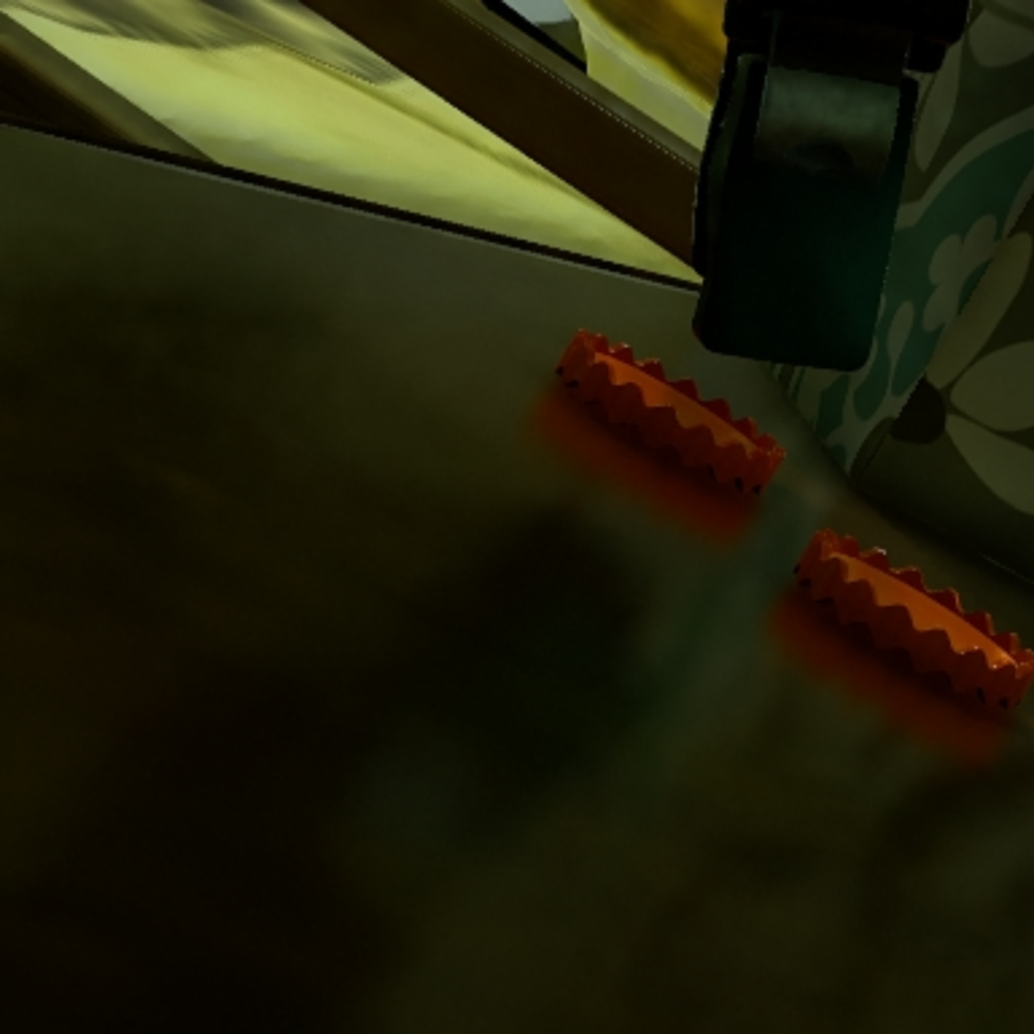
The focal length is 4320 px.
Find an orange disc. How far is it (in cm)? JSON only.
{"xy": [663, 405], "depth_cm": 55.3}
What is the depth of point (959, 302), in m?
0.615
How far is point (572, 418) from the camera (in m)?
0.546
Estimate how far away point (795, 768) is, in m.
0.431
